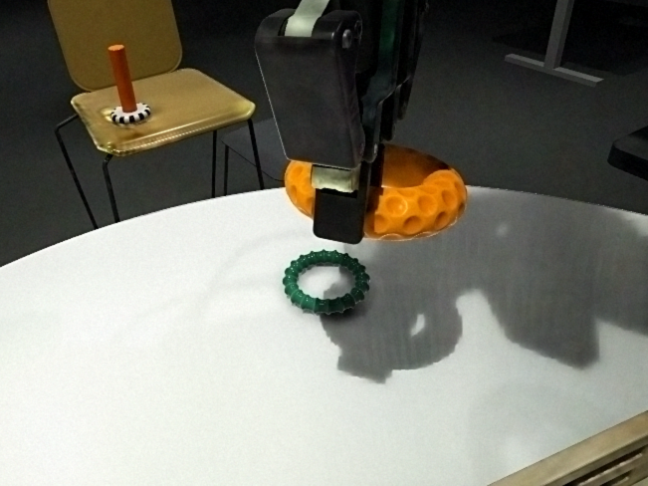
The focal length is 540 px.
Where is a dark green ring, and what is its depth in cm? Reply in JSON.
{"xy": [355, 270], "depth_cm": 40.1}
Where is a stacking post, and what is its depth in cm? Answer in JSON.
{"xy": [124, 88], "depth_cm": 139.1}
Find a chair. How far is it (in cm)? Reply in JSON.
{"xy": [194, 109], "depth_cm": 147.8}
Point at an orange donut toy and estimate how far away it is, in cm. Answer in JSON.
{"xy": [395, 213], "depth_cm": 22.8}
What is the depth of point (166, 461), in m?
0.300
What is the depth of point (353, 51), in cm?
16.6
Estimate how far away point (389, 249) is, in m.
0.433
